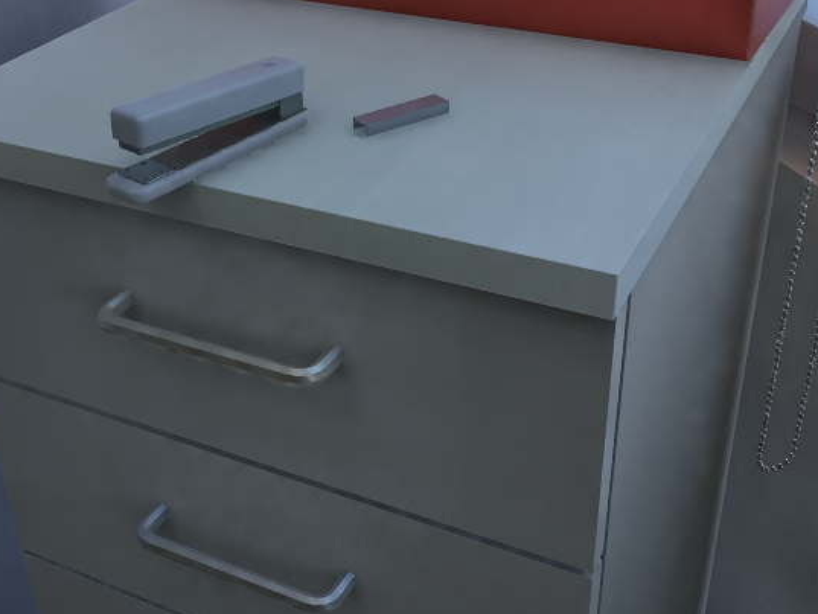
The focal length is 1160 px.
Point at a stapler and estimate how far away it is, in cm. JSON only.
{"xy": [239, 102], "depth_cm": 55.5}
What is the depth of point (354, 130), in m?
0.589
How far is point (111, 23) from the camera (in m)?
0.752
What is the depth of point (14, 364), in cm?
70.5
